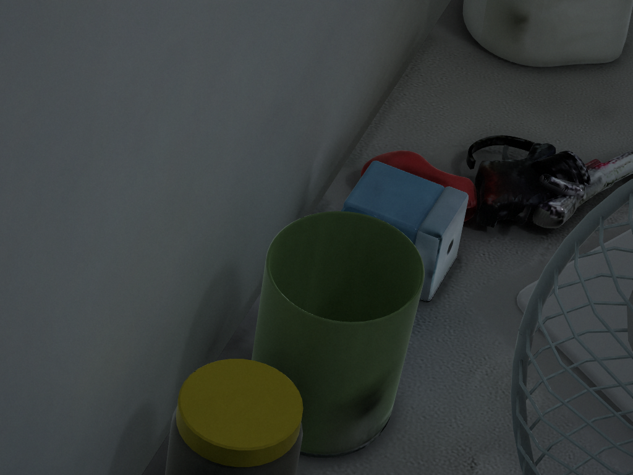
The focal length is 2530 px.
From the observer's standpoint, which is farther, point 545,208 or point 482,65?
point 482,65

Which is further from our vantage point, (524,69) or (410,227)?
(524,69)

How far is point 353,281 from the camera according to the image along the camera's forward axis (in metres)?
1.350

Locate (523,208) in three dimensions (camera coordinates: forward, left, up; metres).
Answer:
(1.470, -0.120, 0.017)

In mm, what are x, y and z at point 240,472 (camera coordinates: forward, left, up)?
(1229, 37, -114)

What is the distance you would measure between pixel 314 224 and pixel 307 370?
0.268 ft

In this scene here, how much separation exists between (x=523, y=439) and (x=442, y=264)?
1.437ft

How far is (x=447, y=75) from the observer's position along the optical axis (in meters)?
1.578

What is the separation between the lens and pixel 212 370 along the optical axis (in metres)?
1.254

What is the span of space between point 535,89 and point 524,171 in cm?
10.9

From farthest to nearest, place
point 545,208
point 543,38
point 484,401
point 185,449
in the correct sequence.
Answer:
point 543,38, point 545,208, point 484,401, point 185,449

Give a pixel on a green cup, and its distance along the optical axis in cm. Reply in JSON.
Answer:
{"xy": [348, 336], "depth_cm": 126.6}

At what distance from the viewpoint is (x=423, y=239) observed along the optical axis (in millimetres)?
1396

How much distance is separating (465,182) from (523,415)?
0.499 meters

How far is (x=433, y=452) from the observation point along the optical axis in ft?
4.402

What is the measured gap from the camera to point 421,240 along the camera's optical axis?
1.398 metres

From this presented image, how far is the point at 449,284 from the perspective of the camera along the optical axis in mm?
1439

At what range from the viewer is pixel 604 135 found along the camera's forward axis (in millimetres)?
1552
